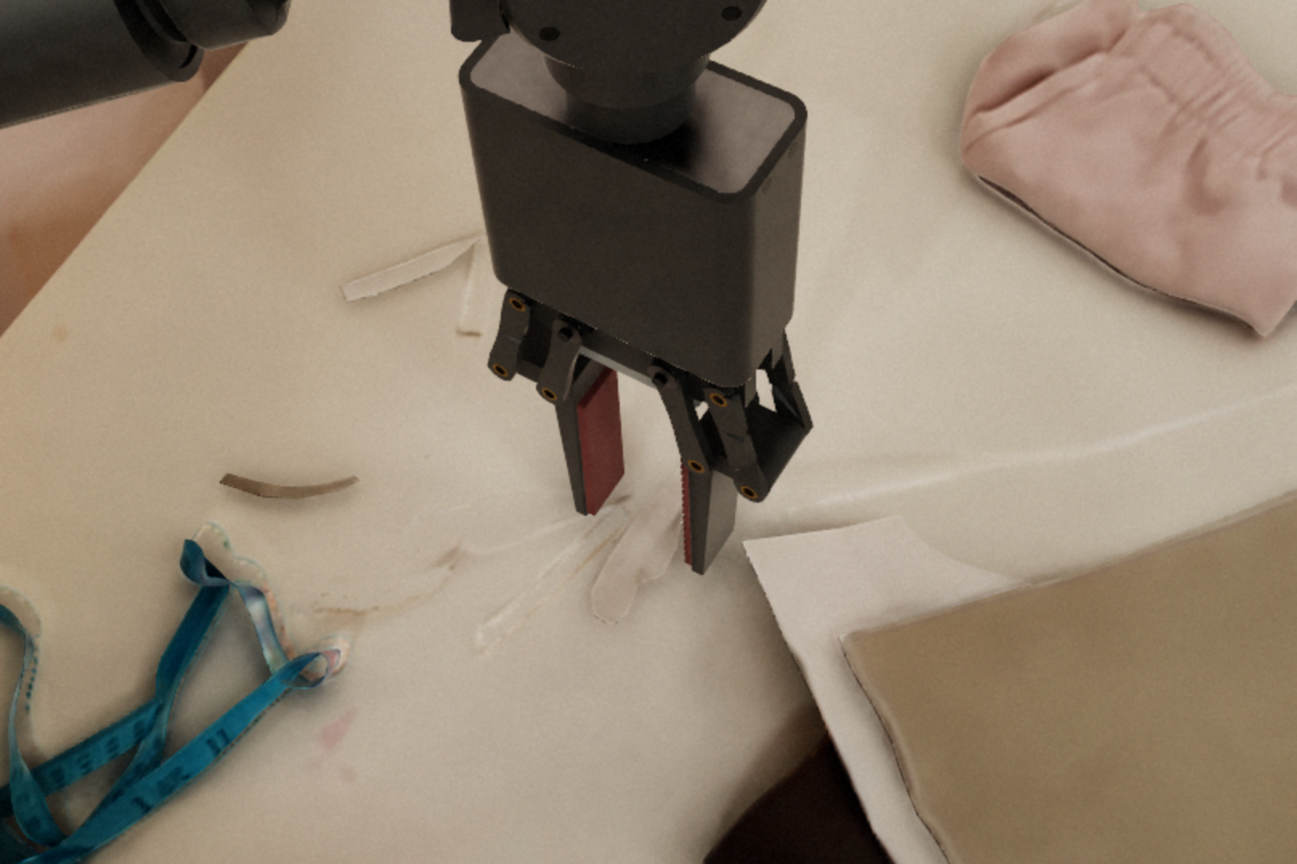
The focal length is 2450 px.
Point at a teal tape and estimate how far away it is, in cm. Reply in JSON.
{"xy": [138, 787], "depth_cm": 83.3}
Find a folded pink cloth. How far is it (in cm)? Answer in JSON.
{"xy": [1138, 129], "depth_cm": 93.7}
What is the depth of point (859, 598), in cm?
85.2
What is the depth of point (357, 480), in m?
0.905
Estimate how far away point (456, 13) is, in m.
0.532
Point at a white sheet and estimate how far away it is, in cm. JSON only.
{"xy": [830, 596], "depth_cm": 85.0}
